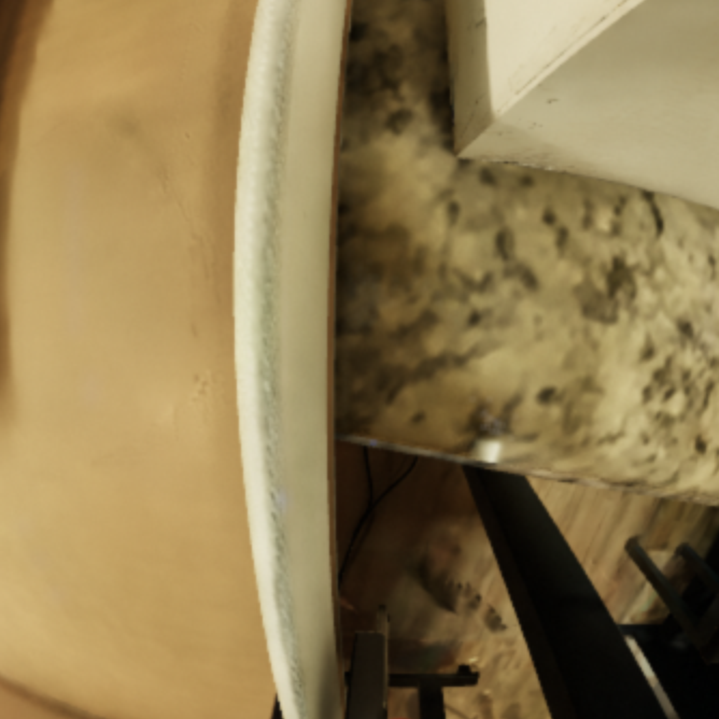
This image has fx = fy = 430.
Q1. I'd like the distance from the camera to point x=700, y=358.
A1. ~8.2 centimetres

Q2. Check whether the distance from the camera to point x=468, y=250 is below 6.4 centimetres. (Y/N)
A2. N

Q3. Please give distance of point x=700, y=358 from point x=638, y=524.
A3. ~127.1 centimetres

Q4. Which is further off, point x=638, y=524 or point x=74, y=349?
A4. Point x=638, y=524

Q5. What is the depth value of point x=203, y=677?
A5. ~10.0 centimetres

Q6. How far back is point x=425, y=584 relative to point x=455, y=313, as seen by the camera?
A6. ~99.4 centimetres

